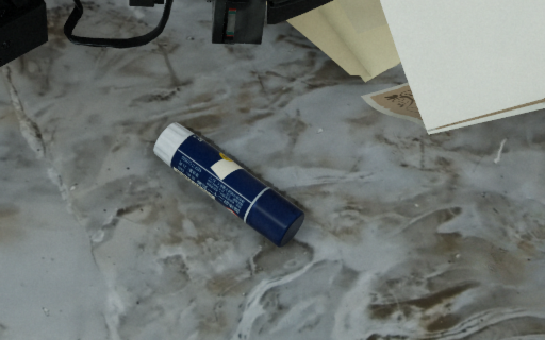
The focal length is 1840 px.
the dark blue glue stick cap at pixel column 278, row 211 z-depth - 107cm
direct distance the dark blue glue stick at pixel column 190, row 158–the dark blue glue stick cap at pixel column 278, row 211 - 6cm
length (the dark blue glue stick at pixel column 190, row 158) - 7cm
